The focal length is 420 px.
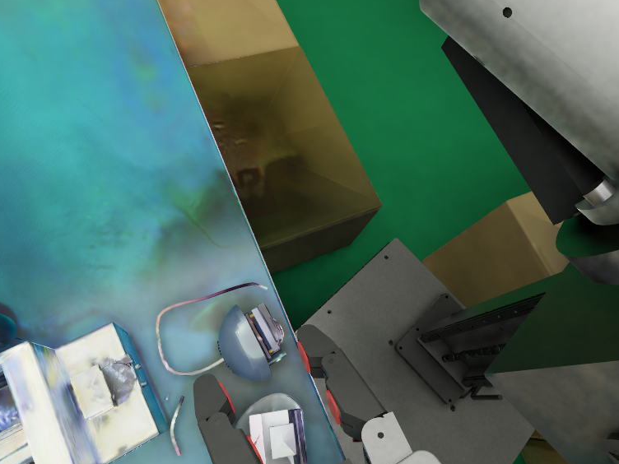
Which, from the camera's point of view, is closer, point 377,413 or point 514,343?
point 514,343

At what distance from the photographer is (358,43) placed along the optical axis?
72.19 inches

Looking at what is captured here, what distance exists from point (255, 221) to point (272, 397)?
635 millimetres

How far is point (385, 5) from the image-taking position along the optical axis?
1.95m

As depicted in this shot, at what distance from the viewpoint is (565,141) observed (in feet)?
0.68

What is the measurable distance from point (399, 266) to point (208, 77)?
76.4 cm

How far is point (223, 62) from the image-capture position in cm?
125.5

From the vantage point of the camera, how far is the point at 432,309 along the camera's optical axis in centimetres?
97.5

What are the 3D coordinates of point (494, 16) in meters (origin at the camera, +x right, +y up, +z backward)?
(0.073, 0.084, -0.166)

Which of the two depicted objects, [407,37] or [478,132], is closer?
[478,132]

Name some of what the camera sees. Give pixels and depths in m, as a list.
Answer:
- grey cover [255,338]: 0.487 m

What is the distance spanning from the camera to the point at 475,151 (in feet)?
5.69

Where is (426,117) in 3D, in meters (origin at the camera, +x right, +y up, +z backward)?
(0.485, 0.475, -1.752)

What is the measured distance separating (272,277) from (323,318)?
468 millimetres

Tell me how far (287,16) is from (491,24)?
6.089 ft

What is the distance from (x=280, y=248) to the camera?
1.14m

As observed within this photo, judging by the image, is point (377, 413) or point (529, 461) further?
point (529, 461)

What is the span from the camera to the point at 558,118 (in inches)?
7.01
